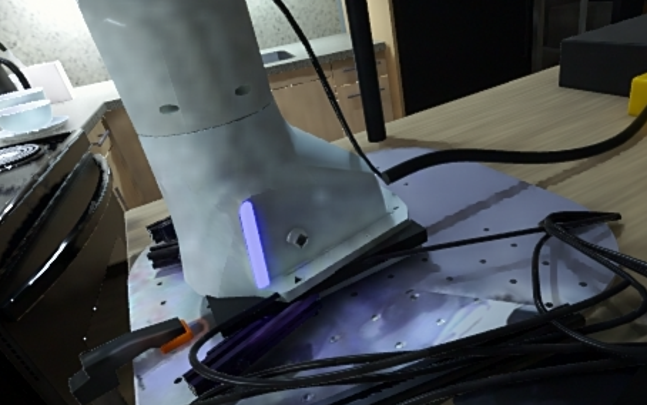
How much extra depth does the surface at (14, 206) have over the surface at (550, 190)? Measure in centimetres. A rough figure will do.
32cm.
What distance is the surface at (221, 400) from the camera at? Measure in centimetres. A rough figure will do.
27cm.
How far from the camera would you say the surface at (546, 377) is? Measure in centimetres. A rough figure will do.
22cm.
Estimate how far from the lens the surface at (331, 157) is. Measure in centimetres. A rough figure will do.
38cm.
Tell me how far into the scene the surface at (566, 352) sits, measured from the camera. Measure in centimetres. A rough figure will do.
23cm.
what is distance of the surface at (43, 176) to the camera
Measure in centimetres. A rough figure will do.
95cm.
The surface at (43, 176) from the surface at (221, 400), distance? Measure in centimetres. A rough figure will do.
84cm.
